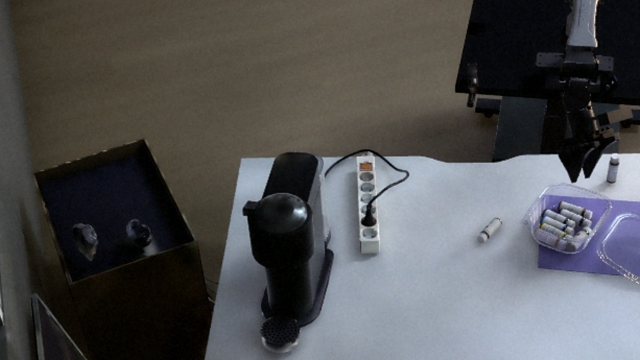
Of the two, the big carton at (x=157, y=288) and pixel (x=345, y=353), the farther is the big carton at (x=157, y=288).
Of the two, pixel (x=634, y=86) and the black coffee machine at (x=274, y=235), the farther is pixel (x=634, y=86).
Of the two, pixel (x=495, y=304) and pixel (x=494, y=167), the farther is pixel (x=494, y=167).
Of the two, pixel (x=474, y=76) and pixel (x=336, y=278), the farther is pixel (x=474, y=76).
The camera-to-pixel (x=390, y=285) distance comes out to 2.34 metres.
